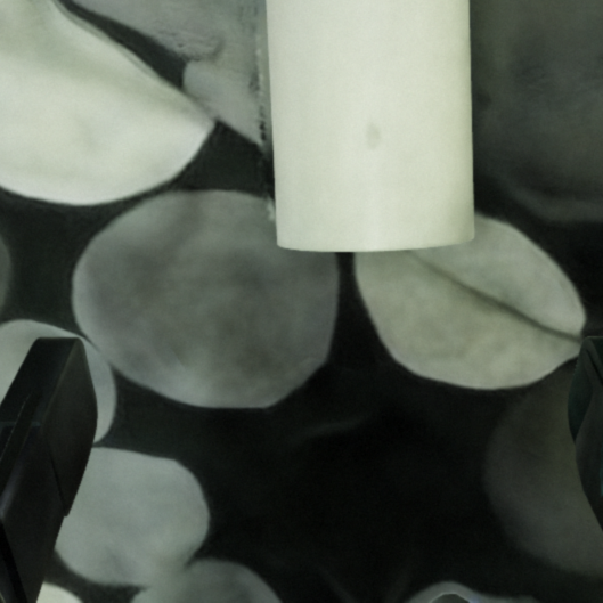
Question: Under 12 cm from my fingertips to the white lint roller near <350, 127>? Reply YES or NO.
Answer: YES

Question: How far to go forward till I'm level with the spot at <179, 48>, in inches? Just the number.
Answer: 5.0

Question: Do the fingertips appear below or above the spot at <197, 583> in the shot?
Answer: above

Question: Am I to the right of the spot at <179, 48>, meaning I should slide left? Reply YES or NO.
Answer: YES

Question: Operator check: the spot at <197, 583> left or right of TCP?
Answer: left

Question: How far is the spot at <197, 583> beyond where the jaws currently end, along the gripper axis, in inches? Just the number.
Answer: 1.7

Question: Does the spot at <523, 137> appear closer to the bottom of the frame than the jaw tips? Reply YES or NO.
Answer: NO

